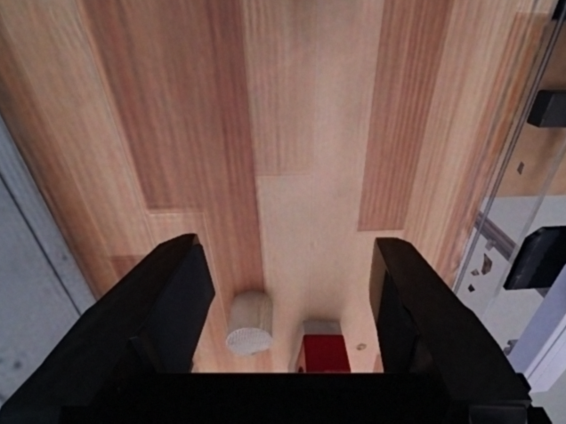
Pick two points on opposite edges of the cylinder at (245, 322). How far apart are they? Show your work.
True size ≈ 2.7 cm
Edge pixels: (228, 322), (272, 324)
Apparent size = √((272 - 228)² + (324 - 322)²) = 44 px
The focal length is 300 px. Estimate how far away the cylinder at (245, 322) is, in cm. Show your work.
Depth = focal length × true size / apparent size = 300 × 2.7 / 44 = 18.4 cm
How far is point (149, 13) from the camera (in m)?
0.12
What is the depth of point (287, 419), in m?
0.05
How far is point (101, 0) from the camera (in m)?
0.12
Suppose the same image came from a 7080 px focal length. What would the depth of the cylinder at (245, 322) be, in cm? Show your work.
Depth = focal length × true size / apparent size = 7080 × 2.7 / 44 = 434.5 cm
